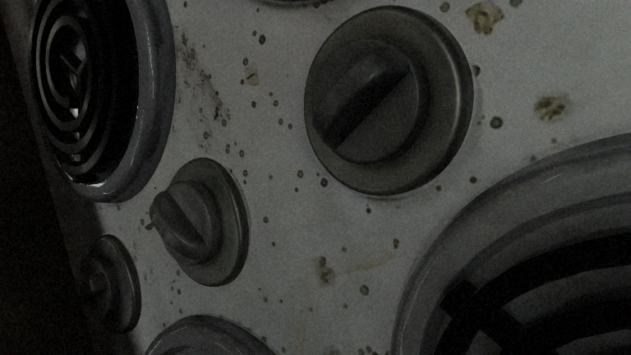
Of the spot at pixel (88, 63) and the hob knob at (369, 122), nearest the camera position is the hob knob at (369, 122).
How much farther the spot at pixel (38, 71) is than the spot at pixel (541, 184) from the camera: 14.7 cm.
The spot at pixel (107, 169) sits 21.7 cm from the camera.
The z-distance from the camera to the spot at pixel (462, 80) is 10.7 cm.
